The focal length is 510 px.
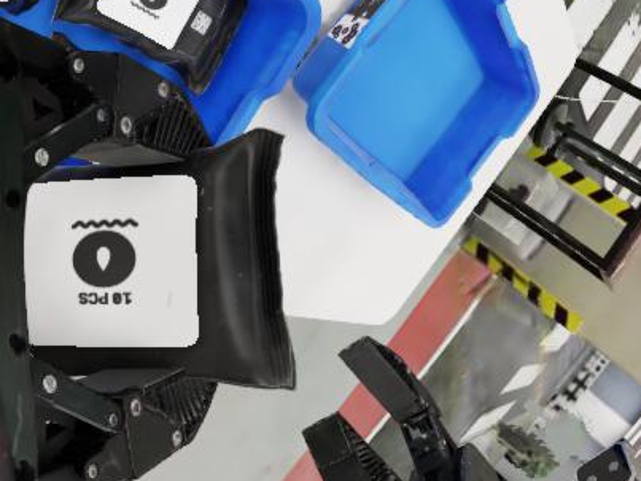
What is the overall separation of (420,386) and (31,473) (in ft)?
1.050

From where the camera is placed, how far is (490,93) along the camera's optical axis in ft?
2.081

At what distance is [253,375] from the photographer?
0.155 m

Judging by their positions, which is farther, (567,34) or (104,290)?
(567,34)

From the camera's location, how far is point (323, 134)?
0.411 meters

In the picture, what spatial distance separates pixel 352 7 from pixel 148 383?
0.395m

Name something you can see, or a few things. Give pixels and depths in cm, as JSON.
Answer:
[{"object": "blue bin", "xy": [366, 89], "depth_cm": 52.2}]

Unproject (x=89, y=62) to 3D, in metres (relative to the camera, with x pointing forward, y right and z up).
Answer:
(0.112, -0.058, 0.043)

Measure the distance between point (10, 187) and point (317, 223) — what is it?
536 millimetres

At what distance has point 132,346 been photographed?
15.3cm

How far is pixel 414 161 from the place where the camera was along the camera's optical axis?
654 mm

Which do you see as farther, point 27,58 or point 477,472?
point 477,472

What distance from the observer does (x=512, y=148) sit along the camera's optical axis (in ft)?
2.694

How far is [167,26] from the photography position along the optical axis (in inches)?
12.34

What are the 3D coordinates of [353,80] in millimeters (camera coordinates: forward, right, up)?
(503, 32, 164)

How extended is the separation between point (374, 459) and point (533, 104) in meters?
0.526

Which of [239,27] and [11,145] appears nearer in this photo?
[11,145]

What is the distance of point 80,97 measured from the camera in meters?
0.118
